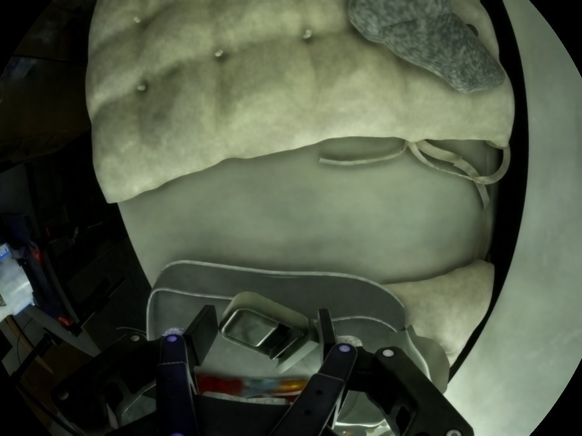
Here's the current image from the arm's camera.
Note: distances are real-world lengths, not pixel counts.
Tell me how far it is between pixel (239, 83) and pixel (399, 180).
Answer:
6.9 inches
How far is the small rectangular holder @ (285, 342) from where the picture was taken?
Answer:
4.7 inches
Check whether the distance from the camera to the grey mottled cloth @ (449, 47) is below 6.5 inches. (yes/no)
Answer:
yes
